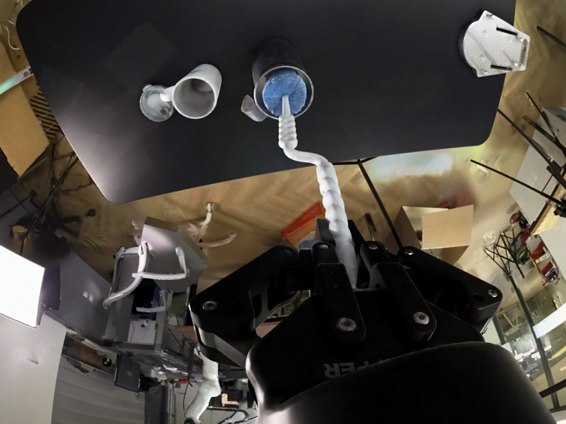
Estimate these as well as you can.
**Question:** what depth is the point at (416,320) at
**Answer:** 2.7 inches

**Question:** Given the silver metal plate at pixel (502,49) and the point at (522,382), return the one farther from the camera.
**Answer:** the silver metal plate at pixel (502,49)

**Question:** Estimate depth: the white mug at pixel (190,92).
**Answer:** 19.6 inches

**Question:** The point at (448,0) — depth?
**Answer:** 14.8 inches

